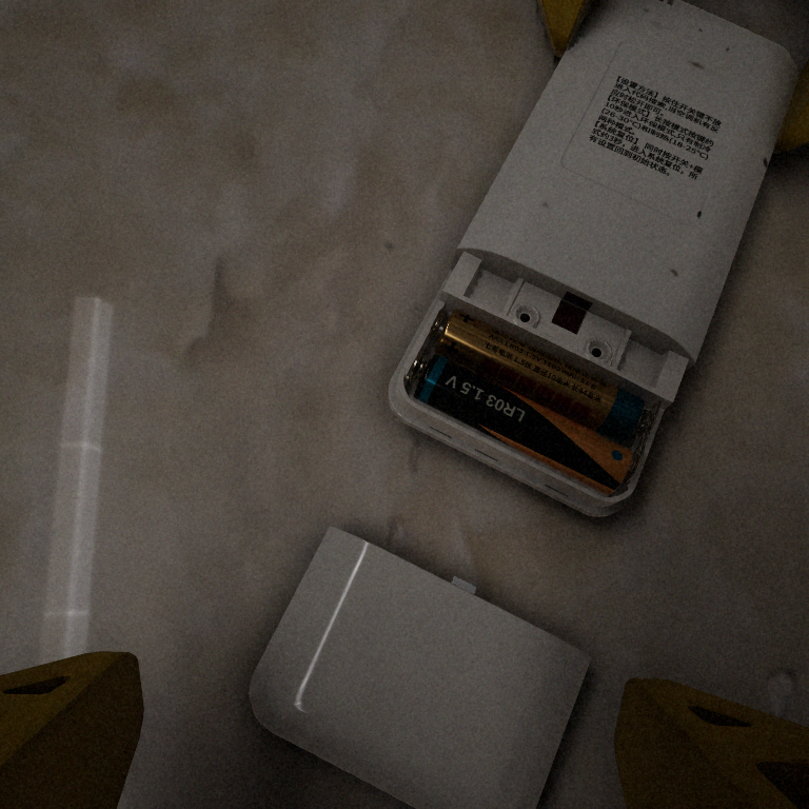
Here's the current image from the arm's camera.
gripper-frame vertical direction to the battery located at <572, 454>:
up
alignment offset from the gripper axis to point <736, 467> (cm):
7.5 to the right / 0.4 up
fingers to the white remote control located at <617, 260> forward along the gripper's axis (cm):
6.7
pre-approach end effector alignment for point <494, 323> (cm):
2.1 to the right / 3.6 up
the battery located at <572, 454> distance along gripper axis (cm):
4.4
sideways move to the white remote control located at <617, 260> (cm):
4.6 to the right
